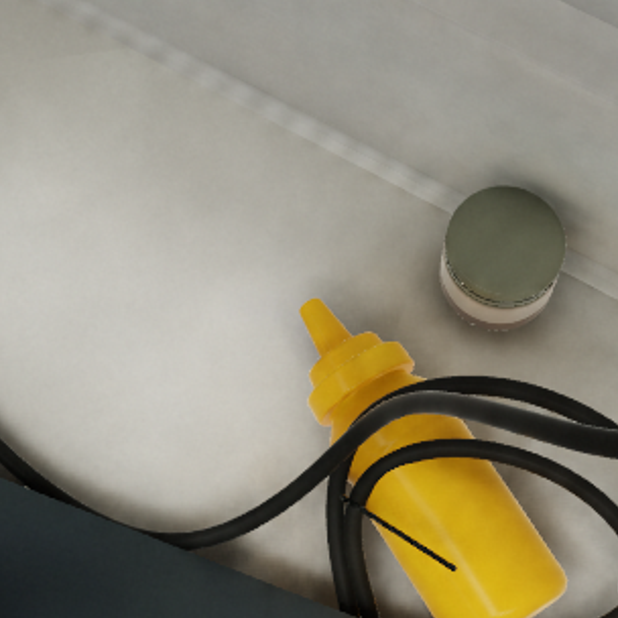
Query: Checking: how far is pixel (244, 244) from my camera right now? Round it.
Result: approximately 46 centimeters
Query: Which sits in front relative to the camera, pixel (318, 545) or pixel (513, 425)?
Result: pixel (513, 425)
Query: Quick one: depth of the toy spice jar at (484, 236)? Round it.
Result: approximately 42 centimeters
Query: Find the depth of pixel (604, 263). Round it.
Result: approximately 45 centimeters
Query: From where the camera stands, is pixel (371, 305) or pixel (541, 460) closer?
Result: pixel (541, 460)
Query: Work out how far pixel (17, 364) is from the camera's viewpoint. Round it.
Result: approximately 45 centimeters
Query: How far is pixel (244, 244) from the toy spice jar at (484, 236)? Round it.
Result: approximately 8 centimeters
